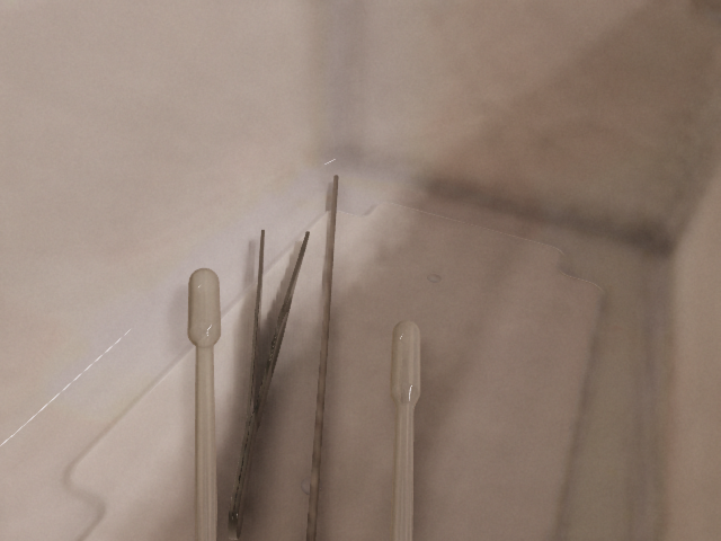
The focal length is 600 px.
> How far back from the lens is the plastic dropper at (400, 366)? Give it in metres. Round it.
approx. 0.20 m
> Depth comparison between the metal tweezers at (241, 499) and point (306, 331): which is farther?
point (306, 331)
> how far between the metal tweezers at (241, 499) and the plastic dropper at (400, 366)
Give it in metres. Round it.
approx. 0.07 m
> For this photo, is point (142, 15) or point (696, 246) closer to the camera?
point (142, 15)
> depth of point (296, 459)
Give it in metres. Round it.
approx. 0.18 m
> Say which is nearer to the lens: point (655, 86) or point (281, 454).
point (281, 454)
> Range to point (465, 68)? Give it in metres. Round it.
approx. 0.29 m
